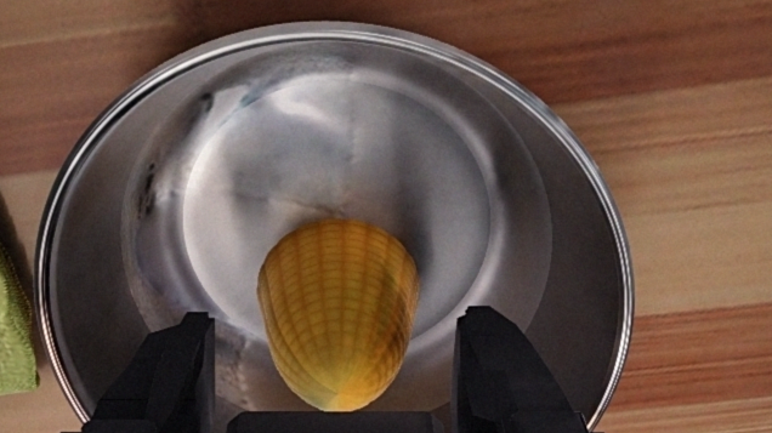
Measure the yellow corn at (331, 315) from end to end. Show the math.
Real size ≈ 3.9 cm
Endpoints: (265, 332), (419, 294)
Size in the image = √((419 − 265)² + (332 − 294)²) = 159 px
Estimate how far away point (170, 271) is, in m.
0.210
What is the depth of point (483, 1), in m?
0.182
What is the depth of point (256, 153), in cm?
19.7
